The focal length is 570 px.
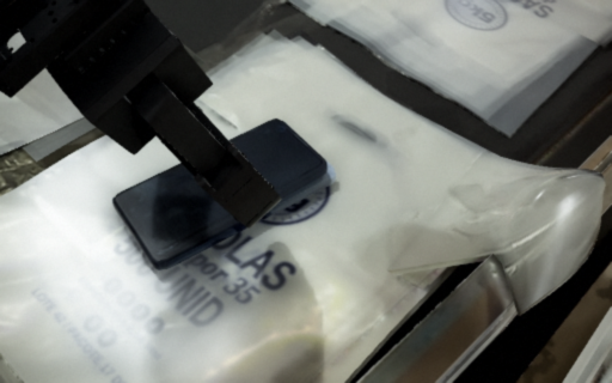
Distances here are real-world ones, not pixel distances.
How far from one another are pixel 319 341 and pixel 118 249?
153 millimetres

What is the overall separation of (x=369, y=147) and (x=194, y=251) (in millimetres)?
170

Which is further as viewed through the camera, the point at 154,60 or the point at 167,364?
the point at 167,364

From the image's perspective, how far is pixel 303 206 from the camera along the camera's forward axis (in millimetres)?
417

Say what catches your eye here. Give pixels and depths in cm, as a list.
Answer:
- translucent plastic packaging [564, 229]: 29.9 cm

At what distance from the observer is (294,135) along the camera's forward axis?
1.486 ft

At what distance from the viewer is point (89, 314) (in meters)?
0.353

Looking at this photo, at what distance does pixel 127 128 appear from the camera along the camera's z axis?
0.270 metres

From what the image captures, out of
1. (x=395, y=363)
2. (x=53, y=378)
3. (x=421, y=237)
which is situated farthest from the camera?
(x=421, y=237)

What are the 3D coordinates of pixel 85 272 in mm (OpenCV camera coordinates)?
(-144, 53, 373)

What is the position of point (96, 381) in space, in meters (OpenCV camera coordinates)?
(-0.118, 0.106, 0.321)

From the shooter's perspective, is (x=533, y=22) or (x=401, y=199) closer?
(x=401, y=199)

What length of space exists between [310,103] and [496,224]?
8.73 inches

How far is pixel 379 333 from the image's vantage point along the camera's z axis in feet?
1.105

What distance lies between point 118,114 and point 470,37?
434mm

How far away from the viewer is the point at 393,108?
19.72 inches

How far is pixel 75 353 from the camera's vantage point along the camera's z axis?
33.4 cm

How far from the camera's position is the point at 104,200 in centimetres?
41.2
